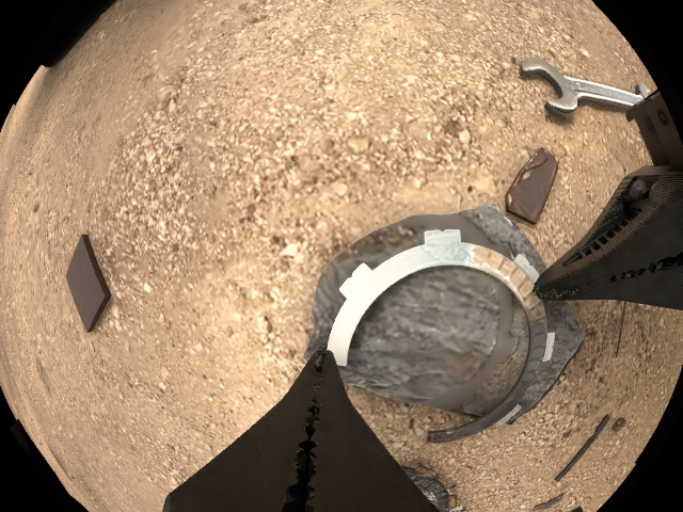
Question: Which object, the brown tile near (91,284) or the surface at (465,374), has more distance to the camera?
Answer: The farther one is the brown tile near (91,284).

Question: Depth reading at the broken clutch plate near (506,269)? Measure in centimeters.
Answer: Around 9.4cm.

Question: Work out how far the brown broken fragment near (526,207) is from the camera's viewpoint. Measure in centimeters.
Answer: Roughly 11.9cm from the viewpoint.

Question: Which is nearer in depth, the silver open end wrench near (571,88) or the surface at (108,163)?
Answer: That's the silver open end wrench near (571,88).

